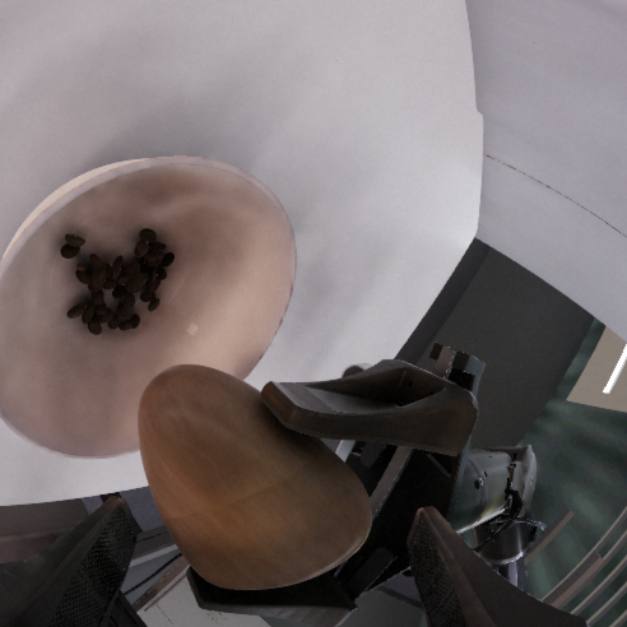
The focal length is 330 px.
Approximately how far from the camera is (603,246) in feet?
1.539

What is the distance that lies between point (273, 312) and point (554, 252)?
0.767 meters

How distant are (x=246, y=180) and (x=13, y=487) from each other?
29.5cm

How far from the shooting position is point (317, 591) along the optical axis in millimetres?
116

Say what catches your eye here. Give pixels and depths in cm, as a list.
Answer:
- brown bowl (219, 454): 8.8 cm

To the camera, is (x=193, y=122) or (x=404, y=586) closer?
(x=193, y=122)

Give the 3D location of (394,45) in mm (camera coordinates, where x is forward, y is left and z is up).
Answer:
(206, -71, 222)

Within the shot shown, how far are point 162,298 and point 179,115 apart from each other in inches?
4.23

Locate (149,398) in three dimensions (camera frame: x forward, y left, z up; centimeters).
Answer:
(9.1, 5.0, -2.7)

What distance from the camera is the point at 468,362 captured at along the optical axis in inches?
4.99

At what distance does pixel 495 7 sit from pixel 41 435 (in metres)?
0.543

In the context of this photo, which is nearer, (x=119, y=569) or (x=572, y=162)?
(x=119, y=569)

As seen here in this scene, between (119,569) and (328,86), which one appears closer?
(119,569)

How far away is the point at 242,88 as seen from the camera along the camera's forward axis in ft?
0.493

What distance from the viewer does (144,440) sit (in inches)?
3.55

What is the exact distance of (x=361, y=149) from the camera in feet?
0.857

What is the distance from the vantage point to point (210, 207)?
15.3 centimetres

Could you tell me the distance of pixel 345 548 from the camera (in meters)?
0.091
